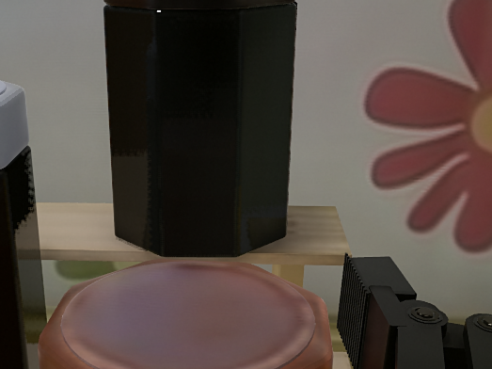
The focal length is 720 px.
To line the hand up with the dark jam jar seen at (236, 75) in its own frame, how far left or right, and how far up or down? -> The in-plane displacement from the gripper axis to the dark jam jar seen at (236, 75) amounts to 2 centimetres to the right and 2 centimetres up.
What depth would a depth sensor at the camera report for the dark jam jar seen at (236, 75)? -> I'd say 25 centimetres.
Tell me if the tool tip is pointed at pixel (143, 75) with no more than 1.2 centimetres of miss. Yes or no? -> no
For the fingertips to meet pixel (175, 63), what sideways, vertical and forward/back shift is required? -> Estimate: 0 centimetres to the right, 3 centimetres up and 12 centimetres forward.
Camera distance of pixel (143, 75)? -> About 25 centimetres.
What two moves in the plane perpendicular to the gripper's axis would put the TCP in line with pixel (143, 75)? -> Aligning the claw with pixel (143, 75) in the gripper frame takes 1 centimetre to the left and 2 centimetres up.
